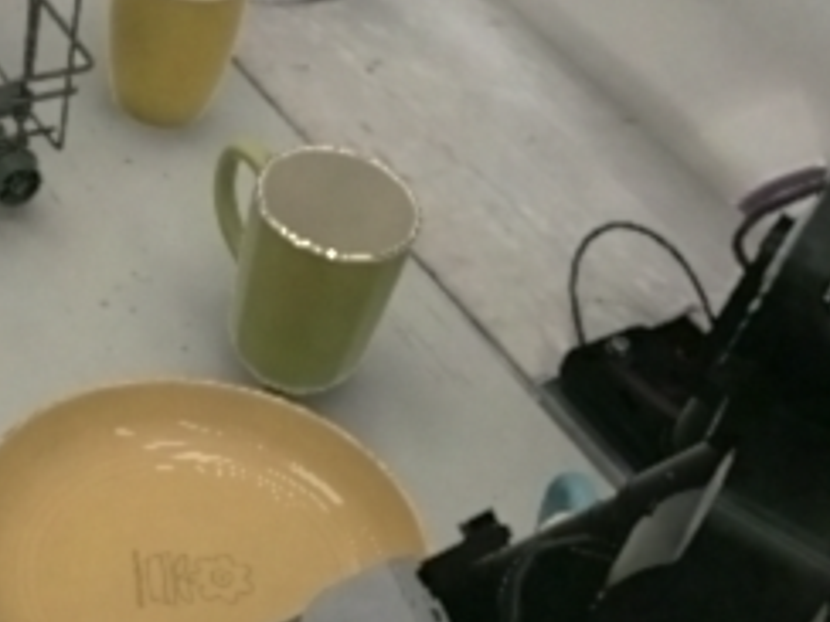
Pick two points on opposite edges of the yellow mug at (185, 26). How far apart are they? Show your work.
Physical size ≈ 7.5 cm
Endpoints: (109, 14), (237, 35)
Size in pixels = √((237 − 109)² + (35 − 14)²) = 130 px
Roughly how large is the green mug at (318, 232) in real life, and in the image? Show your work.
Physical size ≈ 12.4 cm
Endpoints: (318, 146), (318, 390)
Size in pixels = 390 − 146 = 244 px
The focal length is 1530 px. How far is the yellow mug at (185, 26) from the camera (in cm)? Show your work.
Distance from the camera = focal length × physical size / size in pixels = 1530 × 7.5 / 130 = 88.3 cm
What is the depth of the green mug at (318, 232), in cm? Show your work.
Distance from the camera = focal length × physical size / size in pixels = 1530 × 12.4 / 244 = 77.8 cm
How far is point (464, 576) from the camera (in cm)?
49.6
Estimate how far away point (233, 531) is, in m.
0.670
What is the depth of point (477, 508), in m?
0.777
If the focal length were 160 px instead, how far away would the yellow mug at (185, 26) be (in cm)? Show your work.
Distance from the camera = focal length × physical size / size in pixels = 160 × 7.5 / 130 = 9.2 cm
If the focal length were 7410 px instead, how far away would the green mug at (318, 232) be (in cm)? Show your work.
Distance from the camera = focal length × physical size / size in pixels = 7410 × 12.4 / 244 = 376.6 cm
